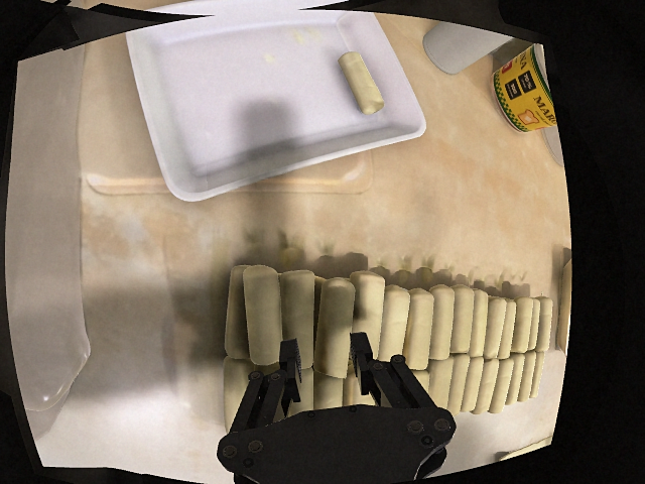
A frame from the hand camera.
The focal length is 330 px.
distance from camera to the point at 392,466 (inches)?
3.6 inches
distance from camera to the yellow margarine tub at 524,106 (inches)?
14.5 inches
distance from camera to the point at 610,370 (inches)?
0.6 inches
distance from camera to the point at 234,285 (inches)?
8.8 inches
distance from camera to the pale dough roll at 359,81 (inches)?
11.2 inches
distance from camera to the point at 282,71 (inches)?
10.7 inches
